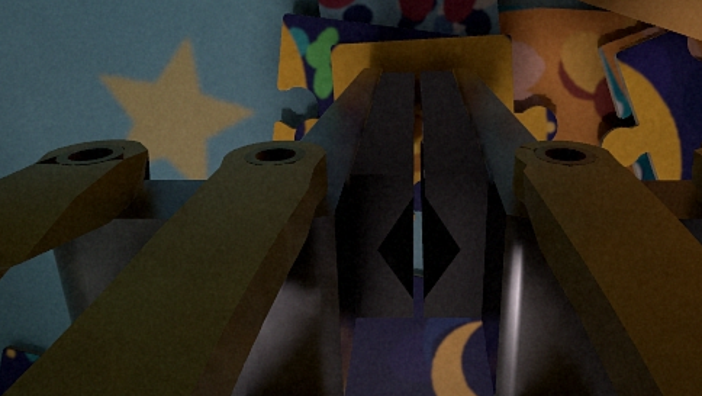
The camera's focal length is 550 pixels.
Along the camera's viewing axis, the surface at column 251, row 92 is 14.8 cm out.
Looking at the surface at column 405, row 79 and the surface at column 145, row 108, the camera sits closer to the surface at column 405, row 79.
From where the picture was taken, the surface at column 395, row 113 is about 9.1 cm away.
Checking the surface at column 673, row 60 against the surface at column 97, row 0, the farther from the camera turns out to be the surface at column 97, row 0.
